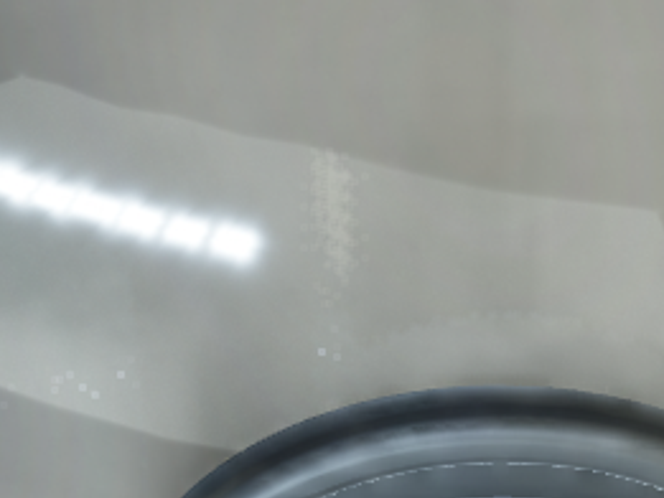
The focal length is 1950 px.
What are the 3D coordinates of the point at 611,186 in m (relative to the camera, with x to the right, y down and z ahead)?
(0.011, -0.002, 0.074)

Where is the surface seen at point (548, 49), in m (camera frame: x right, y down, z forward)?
(0.008, -0.007, 0.071)

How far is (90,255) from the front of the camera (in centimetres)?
7.8

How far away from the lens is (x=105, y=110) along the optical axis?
0.245ft

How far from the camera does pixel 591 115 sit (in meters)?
0.07

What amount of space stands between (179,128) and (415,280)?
0.036ft

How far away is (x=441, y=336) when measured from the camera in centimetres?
7.8

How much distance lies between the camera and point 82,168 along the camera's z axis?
0.08m

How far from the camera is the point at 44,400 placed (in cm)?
8.3

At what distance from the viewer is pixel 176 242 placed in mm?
77

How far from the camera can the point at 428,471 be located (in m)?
0.08

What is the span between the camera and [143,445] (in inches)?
3.28

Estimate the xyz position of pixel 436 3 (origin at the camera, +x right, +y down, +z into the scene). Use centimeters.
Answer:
(0.4, -0.9, 7.1)
